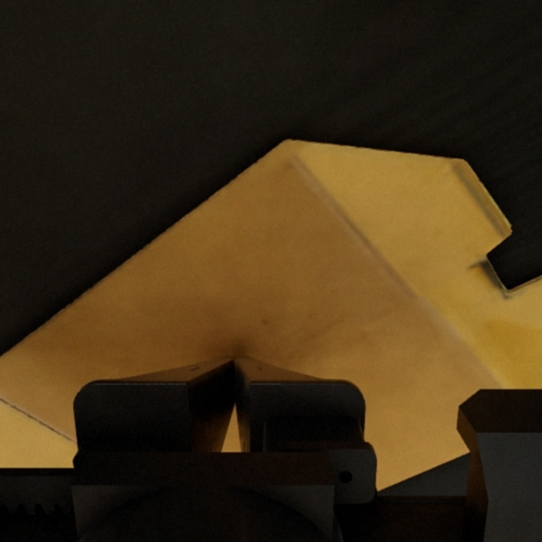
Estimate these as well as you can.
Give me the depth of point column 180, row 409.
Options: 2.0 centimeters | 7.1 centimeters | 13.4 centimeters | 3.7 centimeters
13.4 centimeters
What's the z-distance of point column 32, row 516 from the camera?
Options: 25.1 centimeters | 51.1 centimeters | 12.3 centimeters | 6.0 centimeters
12.3 centimeters
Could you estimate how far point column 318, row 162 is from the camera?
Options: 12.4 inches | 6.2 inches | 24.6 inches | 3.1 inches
6.2 inches
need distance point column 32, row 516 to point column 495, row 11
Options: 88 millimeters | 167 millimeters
167 millimeters
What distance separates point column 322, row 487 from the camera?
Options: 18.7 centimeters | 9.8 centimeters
9.8 centimeters
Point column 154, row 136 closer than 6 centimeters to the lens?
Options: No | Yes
No
